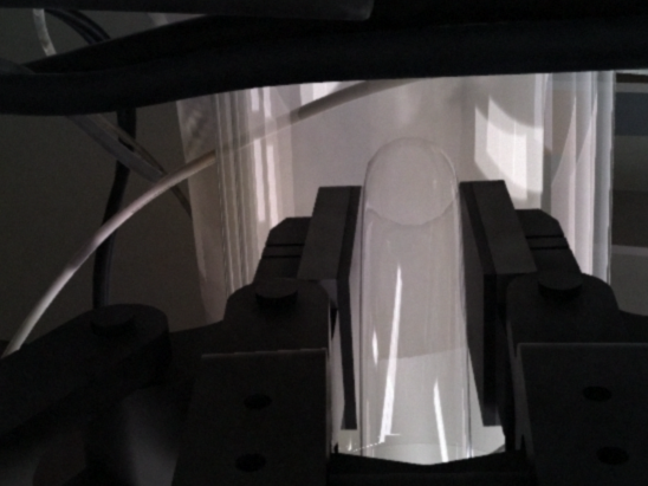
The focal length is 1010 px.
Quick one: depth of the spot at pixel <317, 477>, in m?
0.078 m.

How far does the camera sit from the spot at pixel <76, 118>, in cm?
13.4 cm.

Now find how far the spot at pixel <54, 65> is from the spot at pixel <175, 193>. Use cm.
28.8 cm.

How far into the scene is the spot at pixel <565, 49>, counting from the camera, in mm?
97 mm.

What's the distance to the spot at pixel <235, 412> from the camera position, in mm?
88 mm.

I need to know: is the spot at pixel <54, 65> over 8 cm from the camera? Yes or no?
Yes.

